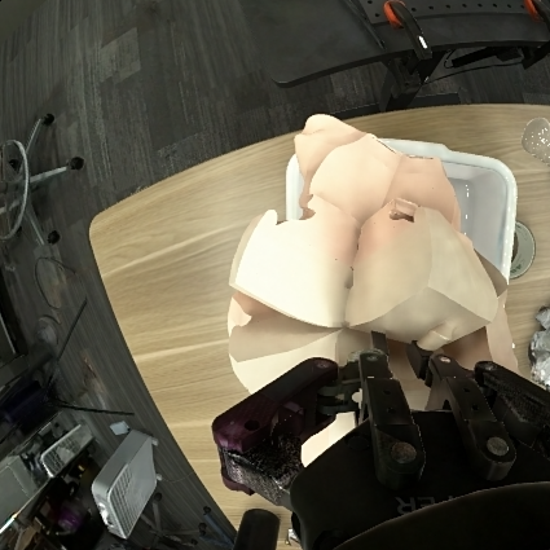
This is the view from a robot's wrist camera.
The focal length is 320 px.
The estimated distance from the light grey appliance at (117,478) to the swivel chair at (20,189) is 1485 mm.
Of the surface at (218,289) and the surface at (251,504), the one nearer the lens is the surface at (218,289).
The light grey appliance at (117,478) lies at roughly 1179 mm from the camera.
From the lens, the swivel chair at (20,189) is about 1209 mm away.
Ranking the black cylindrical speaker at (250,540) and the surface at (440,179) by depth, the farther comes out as the black cylindrical speaker at (250,540).
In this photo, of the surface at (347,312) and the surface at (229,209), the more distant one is the surface at (229,209).
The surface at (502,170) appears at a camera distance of 279 mm.
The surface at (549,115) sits 316 mm from the camera.
